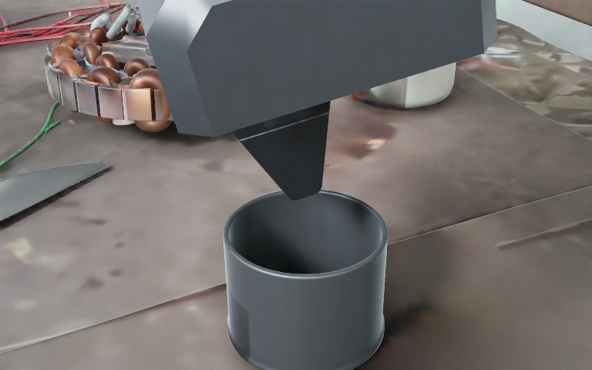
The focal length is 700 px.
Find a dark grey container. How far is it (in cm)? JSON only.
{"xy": [297, 276], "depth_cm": 22.4}
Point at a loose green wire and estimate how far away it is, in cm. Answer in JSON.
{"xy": [52, 109], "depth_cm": 45.2}
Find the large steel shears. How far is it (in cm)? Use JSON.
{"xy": [18, 193], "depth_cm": 35.4}
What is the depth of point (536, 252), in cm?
31.0
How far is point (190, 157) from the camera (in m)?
0.398
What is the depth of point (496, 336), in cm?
26.4
